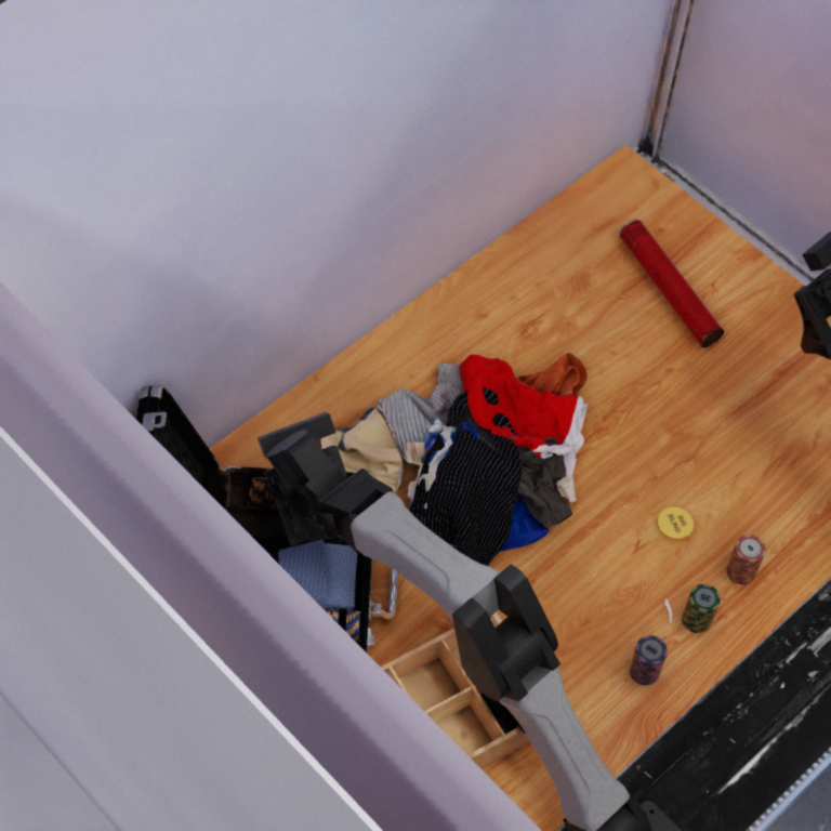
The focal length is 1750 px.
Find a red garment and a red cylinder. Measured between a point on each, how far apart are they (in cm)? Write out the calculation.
Red garment: at (535, 409), depth ≈ 239.9 cm
Red cylinder: at (648, 248), depth ≈ 255.7 cm
Difference across the image ≈ 29.6 cm
Depth difference = 255.7 - 239.9 = 15.8 cm
Distance = sqrt(difference across the image^2 + depth difference^2) = sqrt(29.6^2 + 15.8^2) = 33.6 cm
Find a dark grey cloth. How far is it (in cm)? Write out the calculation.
Location: (549, 501)
Opposite edges: (538, 456), (548, 526)
Size in pixels = sqrt((548 - 538)^2 + (526 - 456)^2) = 71 px
Physical size ≈ 9.8 cm
Depth = focal length * physical size / size in pixels = 1750 * 9.8 / 71 = 241.5 cm
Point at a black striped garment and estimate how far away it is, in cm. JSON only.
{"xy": [474, 525], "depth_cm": 229.6}
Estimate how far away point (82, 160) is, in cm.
179.2
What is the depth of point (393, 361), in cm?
248.1
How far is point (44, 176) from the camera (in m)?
1.77
